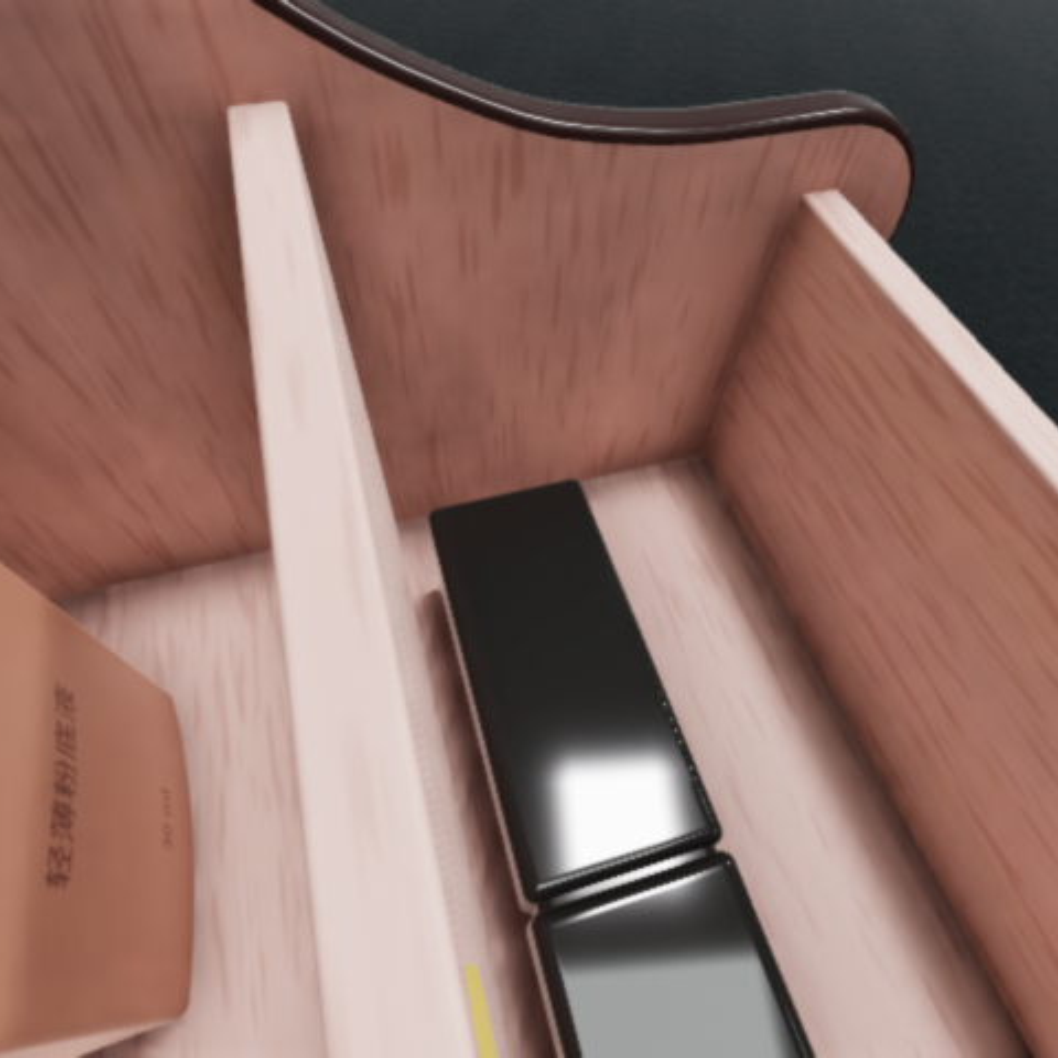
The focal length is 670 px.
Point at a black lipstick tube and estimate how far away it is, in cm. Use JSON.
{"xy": [695, 973], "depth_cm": 5.6}
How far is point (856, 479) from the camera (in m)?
0.075
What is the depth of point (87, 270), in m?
0.059
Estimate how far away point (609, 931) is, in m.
0.057
